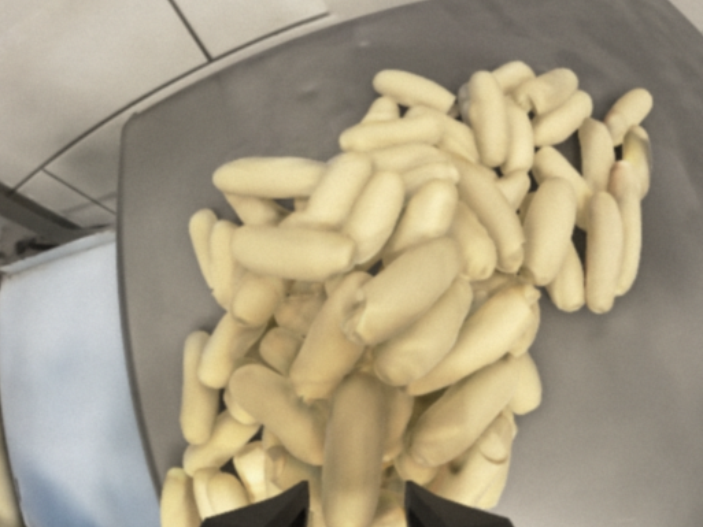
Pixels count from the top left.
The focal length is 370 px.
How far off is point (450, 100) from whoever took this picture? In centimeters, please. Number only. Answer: 27.8
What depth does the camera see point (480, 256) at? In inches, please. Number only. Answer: 7.8
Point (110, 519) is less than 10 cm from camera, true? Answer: no
